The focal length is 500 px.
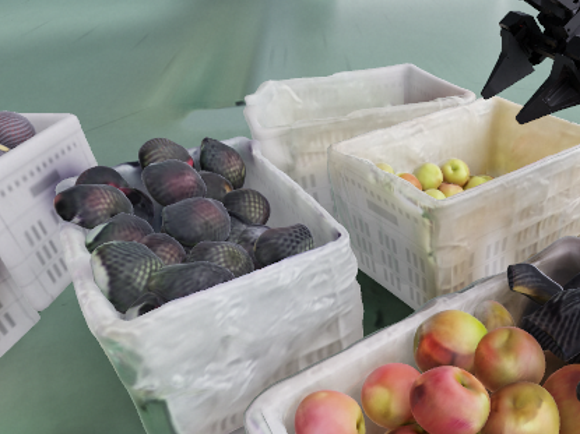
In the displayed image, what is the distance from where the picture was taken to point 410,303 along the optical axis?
100.3cm

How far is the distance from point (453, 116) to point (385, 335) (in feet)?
2.474

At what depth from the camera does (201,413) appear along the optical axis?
2.496ft

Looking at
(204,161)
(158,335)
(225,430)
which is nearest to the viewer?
(158,335)

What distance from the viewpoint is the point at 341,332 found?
81.3 cm

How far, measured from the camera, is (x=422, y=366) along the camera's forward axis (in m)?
0.522

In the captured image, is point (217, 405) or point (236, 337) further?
point (217, 405)

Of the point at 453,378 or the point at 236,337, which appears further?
the point at 236,337

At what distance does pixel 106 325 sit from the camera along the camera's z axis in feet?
2.170

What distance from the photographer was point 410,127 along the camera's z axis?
1.115m

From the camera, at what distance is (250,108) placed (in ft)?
4.263

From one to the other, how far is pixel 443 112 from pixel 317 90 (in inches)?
17.34

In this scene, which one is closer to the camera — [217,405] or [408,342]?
[408,342]

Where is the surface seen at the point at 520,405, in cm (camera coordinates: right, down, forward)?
(22.0, 18.2, 43.4)

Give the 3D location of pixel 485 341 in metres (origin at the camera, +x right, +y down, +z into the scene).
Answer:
(0.206, 0.131, 0.498)

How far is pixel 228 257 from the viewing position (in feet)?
2.611

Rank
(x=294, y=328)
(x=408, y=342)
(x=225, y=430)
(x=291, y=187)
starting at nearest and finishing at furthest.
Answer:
(x=408, y=342)
(x=294, y=328)
(x=225, y=430)
(x=291, y=187)

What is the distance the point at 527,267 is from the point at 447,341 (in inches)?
5.43

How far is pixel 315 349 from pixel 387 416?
329mm

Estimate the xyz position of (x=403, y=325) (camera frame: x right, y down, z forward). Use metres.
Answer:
(0.128, 0.125, 0.561)

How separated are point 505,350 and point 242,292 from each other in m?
0.354

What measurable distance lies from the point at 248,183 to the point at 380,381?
70.7 centimetres

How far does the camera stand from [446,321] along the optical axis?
52.6 centimetres
